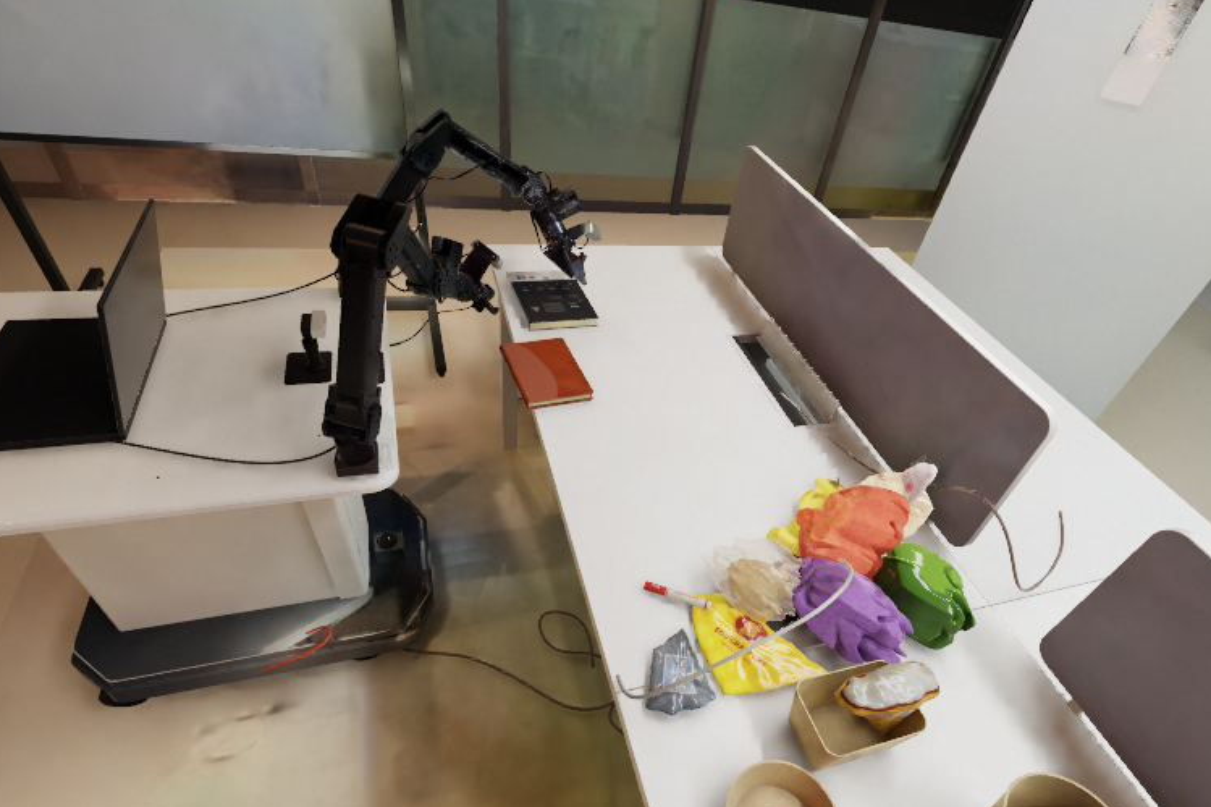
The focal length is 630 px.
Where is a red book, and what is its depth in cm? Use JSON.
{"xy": [535, 374], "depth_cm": 137.8}
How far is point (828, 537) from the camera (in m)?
1.08
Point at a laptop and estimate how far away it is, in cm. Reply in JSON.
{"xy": [18, 388], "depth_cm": 111.3}
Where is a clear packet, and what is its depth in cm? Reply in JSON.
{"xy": [739, 570], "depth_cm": 101.3}
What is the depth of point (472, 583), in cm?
188.1
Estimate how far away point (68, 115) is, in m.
1.99
